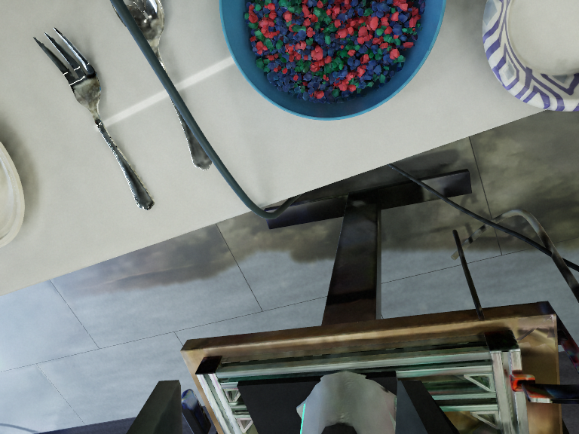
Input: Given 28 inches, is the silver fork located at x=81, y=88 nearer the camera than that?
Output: Yes
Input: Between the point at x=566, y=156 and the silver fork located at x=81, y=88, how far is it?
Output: 50.3 inches
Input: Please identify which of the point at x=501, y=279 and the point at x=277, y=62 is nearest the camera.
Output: The point at x=277, y=62
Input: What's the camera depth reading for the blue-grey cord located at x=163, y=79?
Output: 13.4 inches
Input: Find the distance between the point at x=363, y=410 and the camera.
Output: 22.0 inches
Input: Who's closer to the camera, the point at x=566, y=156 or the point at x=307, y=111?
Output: The point at x=307, y=111
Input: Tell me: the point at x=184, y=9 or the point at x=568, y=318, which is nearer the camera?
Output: The point at x=184, y=9
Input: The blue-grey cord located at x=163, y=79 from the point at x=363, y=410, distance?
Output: 19.4 inches
